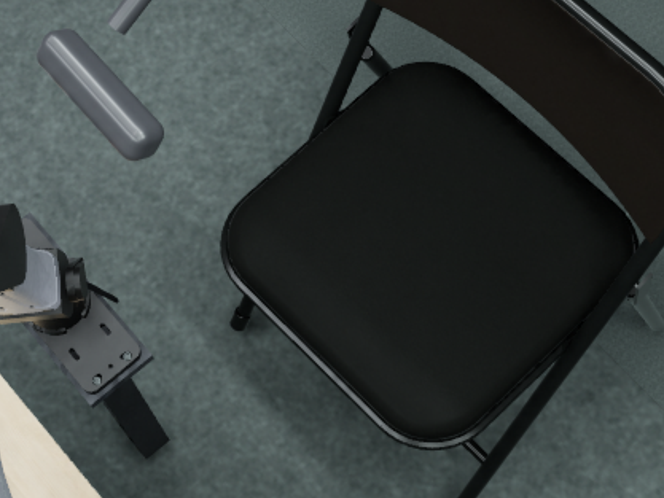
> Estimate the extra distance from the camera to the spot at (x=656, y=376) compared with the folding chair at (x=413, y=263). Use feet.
1.2
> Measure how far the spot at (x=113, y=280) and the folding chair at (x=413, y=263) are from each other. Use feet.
2.0
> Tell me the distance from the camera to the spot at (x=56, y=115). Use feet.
7.3
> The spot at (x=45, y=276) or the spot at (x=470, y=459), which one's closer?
spot at (x=45, y=276)
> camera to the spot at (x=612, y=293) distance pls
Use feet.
5.2
